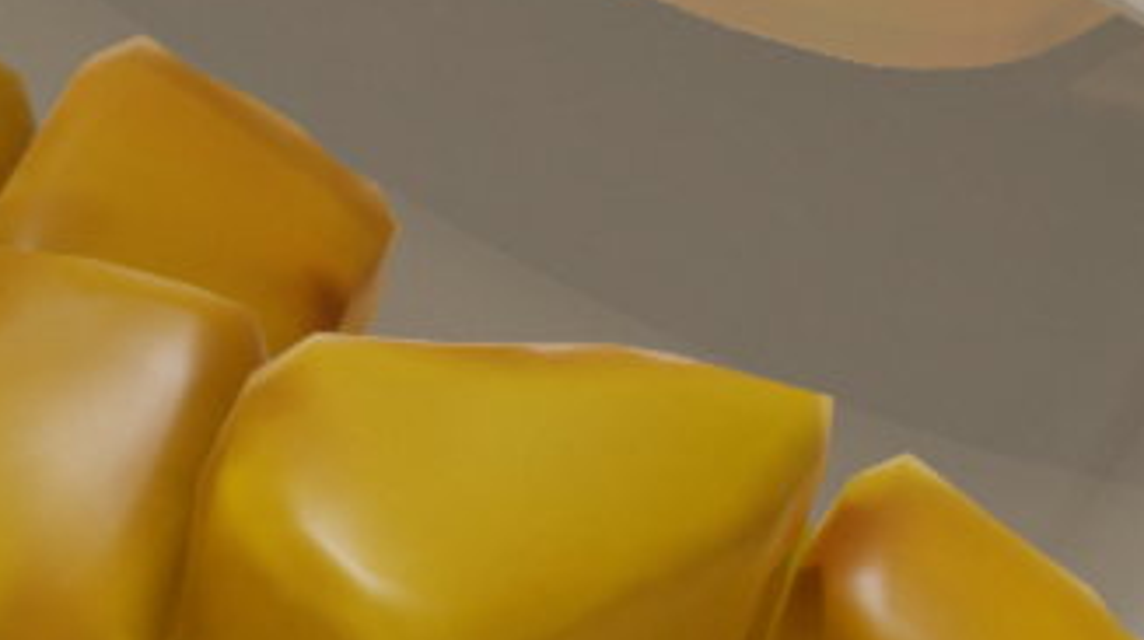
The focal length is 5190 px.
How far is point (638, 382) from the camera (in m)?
0.303
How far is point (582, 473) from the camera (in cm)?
29.7
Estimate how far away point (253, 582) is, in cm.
29.0
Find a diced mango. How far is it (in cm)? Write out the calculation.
Pixel: (606, 533)
Edges: (182, 581), (762, 603)
Apparent size = √((762 - 182)² + (603 - 581)²) = 580 px
Physical size ≈ 3.5 cm
Depth = focal length × physical size / apparent size = 5190 × 3.5 / 580 = 31.3 cm
